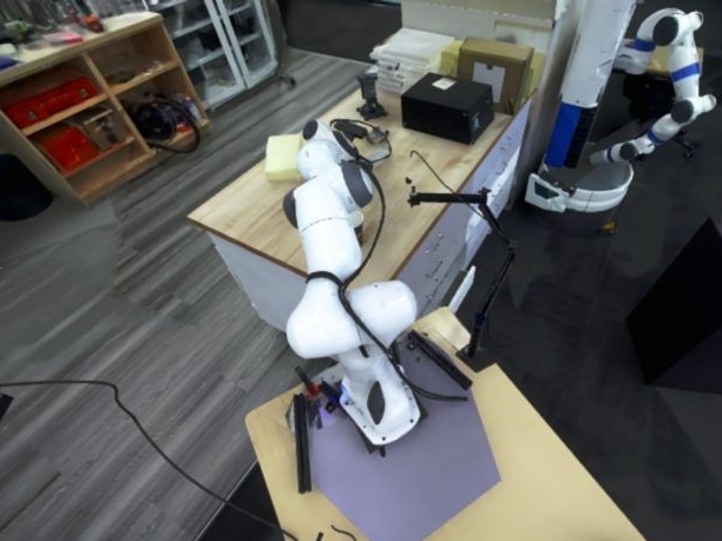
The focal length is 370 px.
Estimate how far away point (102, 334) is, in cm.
206.4
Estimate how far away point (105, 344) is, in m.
2.022
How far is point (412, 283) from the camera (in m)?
1.370
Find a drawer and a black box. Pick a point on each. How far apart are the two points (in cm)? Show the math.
Drawer: at (484, 172), depth ≈ 167.9 cm
Black box: at (422, 111), depth ≈ 156.5 cm
Difference in the image plane ≈ 36.5 cm
Depth difference = 167.9 - 156.5 = 11.4 cm
Straight-line distance = √(difference in the image plane² + depth difference²) = √(36.5² + 11.4²) = 38.2 cm
